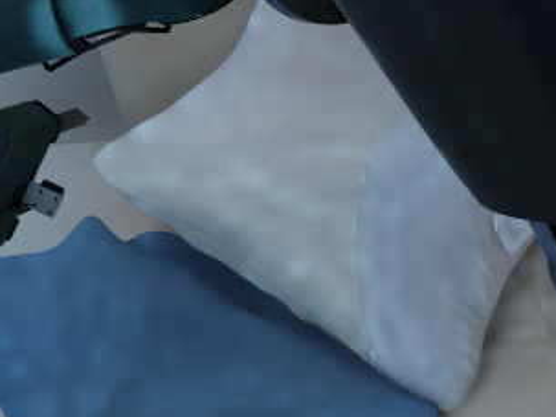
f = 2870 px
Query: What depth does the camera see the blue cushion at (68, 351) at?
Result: Roughly 2.81 m.
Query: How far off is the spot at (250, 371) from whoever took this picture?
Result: Roughly 2.81 m.
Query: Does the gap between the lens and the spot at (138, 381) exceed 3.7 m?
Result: No.
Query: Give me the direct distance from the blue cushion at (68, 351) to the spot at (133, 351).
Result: Roughly 0.06 m.
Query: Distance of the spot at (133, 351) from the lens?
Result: Roughly 2.80 m.
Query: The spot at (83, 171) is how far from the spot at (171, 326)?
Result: Roughly 0.55 m.
